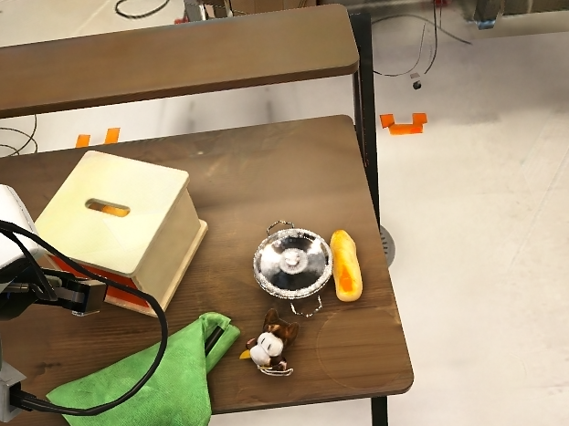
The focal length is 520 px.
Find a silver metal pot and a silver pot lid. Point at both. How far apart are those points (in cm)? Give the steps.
Silver metal pot: pixel (296, 300), depth ≈ 62.9 cm
Silver pot lid: pixel (287, 275), depth ≈ 63.1 cm
Difference across the image ≈ 3.2 cm
Depth difference = 63.1 − 62.9 = 0.2 cm
Distance = √(difference across the image² + depth difference²) = √(3.2² + 0.2²) = 3.2 cm
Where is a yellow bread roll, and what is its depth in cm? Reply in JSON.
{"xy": [344, 282], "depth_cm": 63.1}
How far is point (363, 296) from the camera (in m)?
0.64
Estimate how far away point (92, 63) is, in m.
0.74
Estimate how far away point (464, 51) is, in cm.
195.5
